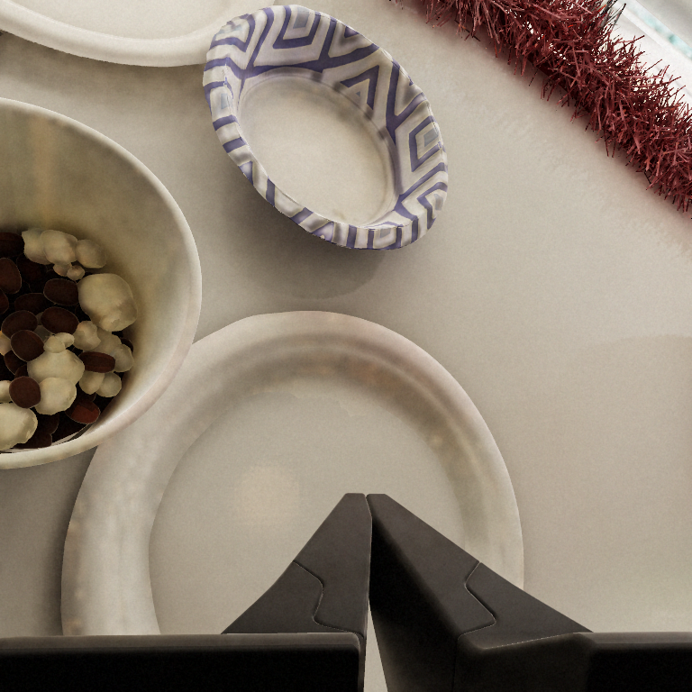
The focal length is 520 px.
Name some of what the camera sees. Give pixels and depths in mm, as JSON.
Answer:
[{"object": "coffee bean", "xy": [26, 319], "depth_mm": 161}, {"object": "blue patterned paper bowl", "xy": [386, 149], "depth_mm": 342}, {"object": "white plate", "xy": [367, 381], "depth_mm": 286}, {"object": "red tinsel garland", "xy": [671, 158], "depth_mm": 495}]

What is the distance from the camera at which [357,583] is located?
6.6 centimetres

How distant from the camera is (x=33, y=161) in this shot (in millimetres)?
144

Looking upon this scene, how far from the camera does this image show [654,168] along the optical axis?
1.634 ft

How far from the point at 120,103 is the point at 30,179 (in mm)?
148

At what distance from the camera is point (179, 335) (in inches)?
5.28

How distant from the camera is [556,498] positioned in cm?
32.9

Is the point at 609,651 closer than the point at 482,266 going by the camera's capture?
Yes

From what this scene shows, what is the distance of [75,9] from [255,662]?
0.342 meters

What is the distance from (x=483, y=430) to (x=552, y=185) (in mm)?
252

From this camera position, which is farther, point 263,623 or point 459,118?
point 459,118

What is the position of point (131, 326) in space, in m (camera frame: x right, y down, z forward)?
(-0.077, -0.007, 0.187)

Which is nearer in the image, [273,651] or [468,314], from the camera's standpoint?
[273,651]

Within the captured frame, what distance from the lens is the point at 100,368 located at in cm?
17.0

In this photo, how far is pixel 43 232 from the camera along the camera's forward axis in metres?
0.164

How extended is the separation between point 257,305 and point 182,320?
0.448 ft

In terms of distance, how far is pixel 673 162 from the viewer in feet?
1.587

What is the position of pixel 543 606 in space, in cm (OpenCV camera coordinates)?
(2.3, 3.1, 6.1)
